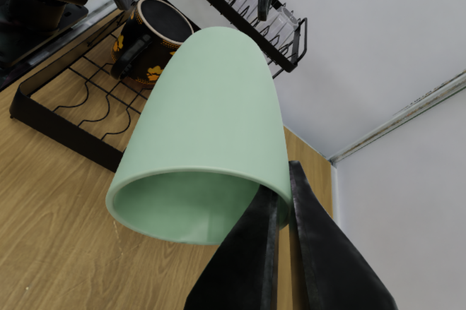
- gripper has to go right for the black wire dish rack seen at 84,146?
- No
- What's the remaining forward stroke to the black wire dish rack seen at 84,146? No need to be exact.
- Roughly 9 in ahead of the tips.
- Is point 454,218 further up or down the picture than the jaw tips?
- Point 454,218 is further down in the picture.
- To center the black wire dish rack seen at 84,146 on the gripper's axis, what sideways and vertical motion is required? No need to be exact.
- Go 10 in to the left and 4 in down.
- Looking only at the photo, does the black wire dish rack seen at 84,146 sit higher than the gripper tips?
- Yes.
